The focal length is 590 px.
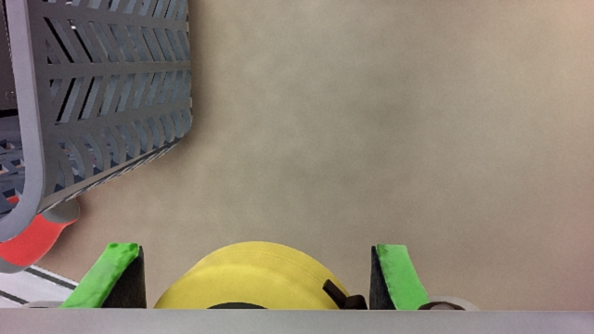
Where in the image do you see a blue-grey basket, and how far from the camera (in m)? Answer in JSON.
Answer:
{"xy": [146, 114], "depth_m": 0.222}

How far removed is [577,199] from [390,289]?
160 millimetres

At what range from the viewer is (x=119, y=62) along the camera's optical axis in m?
0.20

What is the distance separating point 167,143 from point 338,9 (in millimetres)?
94

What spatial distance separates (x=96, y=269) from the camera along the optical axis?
13.3cm

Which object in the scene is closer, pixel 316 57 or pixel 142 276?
pixel 142 276

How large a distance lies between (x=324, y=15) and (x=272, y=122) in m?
0.05

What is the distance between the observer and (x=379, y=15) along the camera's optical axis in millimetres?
251

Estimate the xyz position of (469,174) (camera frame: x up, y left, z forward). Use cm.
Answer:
(-0.3, -7.5, 25.4)

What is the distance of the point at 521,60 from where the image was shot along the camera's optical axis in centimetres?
24.1

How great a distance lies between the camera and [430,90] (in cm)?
25.1

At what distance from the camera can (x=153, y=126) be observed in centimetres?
23.2

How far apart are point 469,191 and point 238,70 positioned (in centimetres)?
11.7

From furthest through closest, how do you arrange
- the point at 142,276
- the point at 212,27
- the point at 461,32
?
the point at 212,27
the point at 461,32
the point at 142,276

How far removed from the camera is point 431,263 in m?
0.27

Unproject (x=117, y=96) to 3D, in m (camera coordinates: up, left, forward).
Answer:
(0.024, 0.061, 0.200)

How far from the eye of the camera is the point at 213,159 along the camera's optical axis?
0.919 ft

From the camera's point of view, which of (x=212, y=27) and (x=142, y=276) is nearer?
(x=142, y=276)
